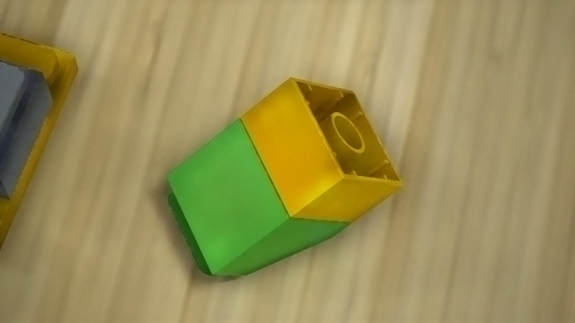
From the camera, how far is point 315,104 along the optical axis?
0.41 metres

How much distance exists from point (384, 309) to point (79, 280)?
8.4cm

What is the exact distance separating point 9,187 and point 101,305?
4.1 cm

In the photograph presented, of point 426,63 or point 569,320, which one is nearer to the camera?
point 569,320

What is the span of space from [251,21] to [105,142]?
5.7cm

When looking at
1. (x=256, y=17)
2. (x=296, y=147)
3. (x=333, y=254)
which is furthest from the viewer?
(x=256, y=17)

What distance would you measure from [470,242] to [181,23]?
10.8 centimetres

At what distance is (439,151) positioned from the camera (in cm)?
42.7

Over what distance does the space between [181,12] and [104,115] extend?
4.0 cm

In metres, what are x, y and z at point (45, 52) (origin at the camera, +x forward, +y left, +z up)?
(0.423, 0.069, 0.031)

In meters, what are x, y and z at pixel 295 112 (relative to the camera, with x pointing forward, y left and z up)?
(0.388, -0.002, 0.013)

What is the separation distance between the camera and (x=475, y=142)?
42.8cm

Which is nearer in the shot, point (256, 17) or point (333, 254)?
point (333, 254)

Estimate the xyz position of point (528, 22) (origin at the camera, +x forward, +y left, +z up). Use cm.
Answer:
(44.3, -7.2, 4.1)

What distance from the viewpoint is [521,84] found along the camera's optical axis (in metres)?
0.43

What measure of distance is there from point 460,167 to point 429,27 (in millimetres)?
46

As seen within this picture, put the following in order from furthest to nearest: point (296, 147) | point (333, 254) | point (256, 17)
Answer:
point (256, 17)
point (333, 254)
point (296, 147)

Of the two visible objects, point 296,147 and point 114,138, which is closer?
point 296,147

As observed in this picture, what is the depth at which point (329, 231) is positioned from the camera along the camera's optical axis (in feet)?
1.35

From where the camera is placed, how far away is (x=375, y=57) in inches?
17.28

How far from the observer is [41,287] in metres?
0.41

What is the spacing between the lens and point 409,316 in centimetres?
40.8

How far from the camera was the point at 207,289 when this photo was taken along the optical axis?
0.41 meters
